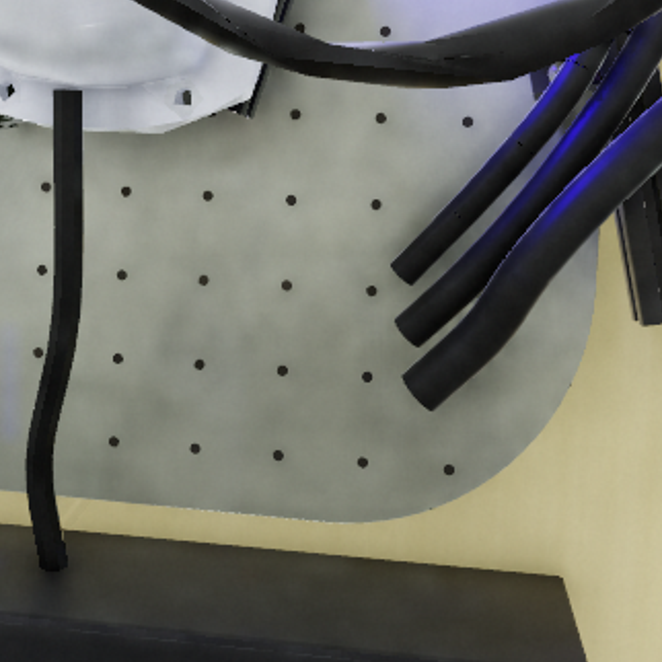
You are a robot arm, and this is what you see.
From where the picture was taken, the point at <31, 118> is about 35.4 centimeters away.
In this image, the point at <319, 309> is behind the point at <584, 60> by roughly 7.6 centimeters.
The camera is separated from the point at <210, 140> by 38.6 centimeters.
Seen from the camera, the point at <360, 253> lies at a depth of 38.4 centimeters.
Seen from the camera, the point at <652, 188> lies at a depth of 34.3 centimeters.
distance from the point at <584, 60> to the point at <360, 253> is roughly 13.3 centimeters
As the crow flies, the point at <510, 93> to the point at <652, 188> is 7.6 centimeters.
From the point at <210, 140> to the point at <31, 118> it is 7.9 centimeters.
